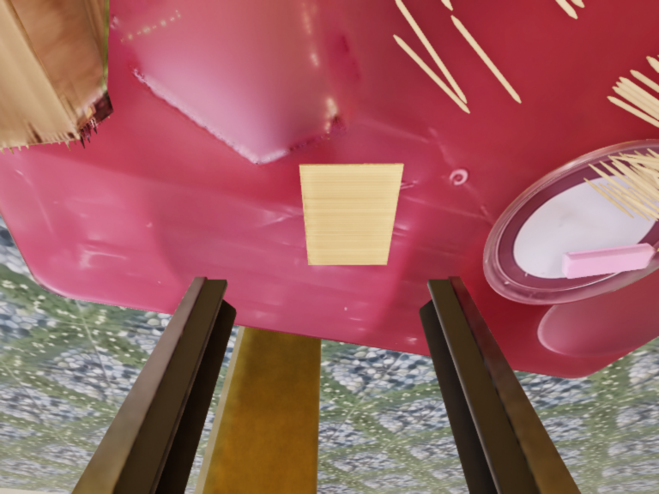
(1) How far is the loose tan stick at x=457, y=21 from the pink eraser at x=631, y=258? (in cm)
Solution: about 21.9 centimeters
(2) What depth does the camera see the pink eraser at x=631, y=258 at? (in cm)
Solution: about 22.8 centimeters
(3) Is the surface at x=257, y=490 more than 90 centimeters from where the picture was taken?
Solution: no
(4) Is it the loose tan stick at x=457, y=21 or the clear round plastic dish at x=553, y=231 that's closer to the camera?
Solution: the loose tan stick
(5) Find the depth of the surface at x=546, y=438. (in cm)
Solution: about 7.2 centimeters
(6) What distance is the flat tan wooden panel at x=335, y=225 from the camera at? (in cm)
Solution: about 22.2 centimeters
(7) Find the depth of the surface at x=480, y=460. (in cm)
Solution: about 8.0 centimeters
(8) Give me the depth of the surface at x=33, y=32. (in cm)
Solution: about 11.7 centimeters
